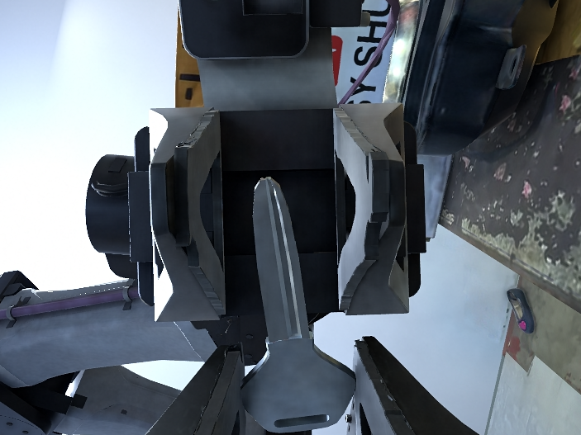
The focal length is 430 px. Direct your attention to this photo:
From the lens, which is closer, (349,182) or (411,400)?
(411,400)

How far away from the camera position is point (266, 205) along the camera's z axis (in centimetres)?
6.9

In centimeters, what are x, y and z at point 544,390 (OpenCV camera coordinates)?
(93.4, 63.9, 158.0)

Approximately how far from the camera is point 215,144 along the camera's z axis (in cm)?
10.8

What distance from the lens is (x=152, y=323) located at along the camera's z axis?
0.279 m

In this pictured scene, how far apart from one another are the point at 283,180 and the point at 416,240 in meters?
0.051

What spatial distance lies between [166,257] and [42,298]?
0.303m

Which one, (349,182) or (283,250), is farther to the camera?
(349,182)

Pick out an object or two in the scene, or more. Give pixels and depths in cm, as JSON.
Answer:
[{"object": "silver key", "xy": [293, 363], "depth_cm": 8.7}]

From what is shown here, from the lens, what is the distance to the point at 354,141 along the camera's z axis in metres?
0.082

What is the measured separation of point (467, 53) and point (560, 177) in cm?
10.6

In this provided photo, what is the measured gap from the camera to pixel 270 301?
0.079 m

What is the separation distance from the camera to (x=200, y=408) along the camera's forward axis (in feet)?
0.222

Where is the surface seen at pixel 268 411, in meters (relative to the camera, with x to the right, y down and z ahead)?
(-0.005, 0.042, 0.093)

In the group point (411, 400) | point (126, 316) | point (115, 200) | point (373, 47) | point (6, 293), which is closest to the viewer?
point (411, 400)

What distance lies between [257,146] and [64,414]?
333 mm

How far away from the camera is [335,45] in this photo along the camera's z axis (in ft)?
1.439

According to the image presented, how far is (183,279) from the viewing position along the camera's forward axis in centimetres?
9.0
